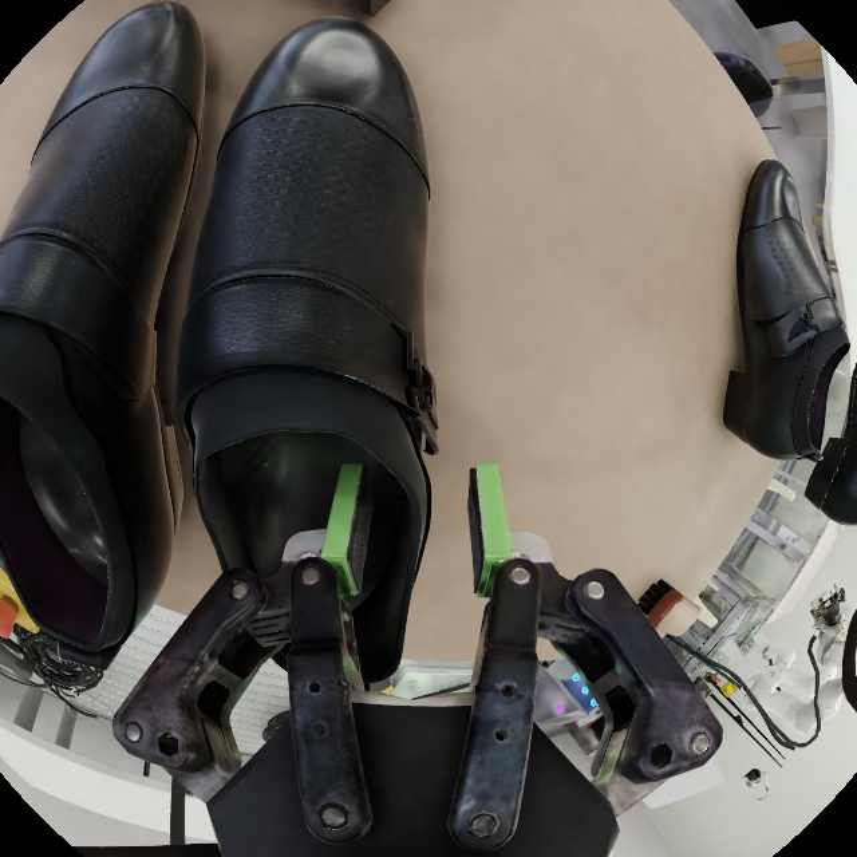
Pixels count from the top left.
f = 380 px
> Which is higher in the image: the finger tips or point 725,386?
In the image, point 725,386 appears higher than the finger tips.
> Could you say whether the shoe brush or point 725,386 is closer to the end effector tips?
Point 725,386 is closer.
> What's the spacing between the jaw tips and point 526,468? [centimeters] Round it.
It measures 11 cm.
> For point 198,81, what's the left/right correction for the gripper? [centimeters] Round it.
From here, 9 cm to the left.
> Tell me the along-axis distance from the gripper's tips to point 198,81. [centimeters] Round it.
Still 5 cm.
